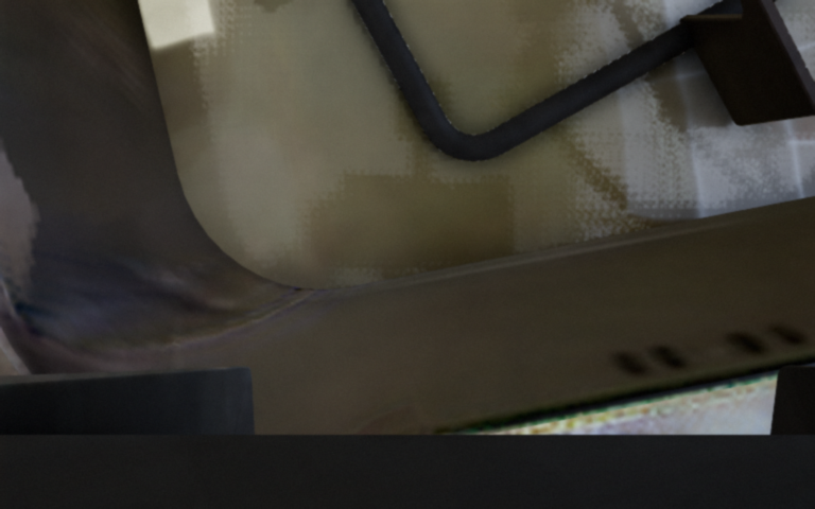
Compute the distance along the gripper's forward axis from the finger tips to the black rectangular plate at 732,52. Use centimetres. Answer: 17.2
I'm teleoperating. How do I nudge the gripper in its own frame to get to the point at 448,90? Use centimetres. Answer: left: 0.0; up: 3.7; forward: 20.1
How far does the arm still need to advance before the fingertips are even with the point at 137,340? Use centimetres. Answer: 10.2
Report the horizontal and vertical correction that brings the gripper in line with the black rectangular plate. Use centimetres. Answer: right: 9.6; up: 5.1
Advance the TCP 9.2cm along its approach direction: would it remain short of the point at 393,351? Answer: Yes
L/R offset to the point at 137,340 from the tips? Use centimetres. Answer: left: 9.2
Gripper needs to go left or right to reach the point at 393,351? Answer: left
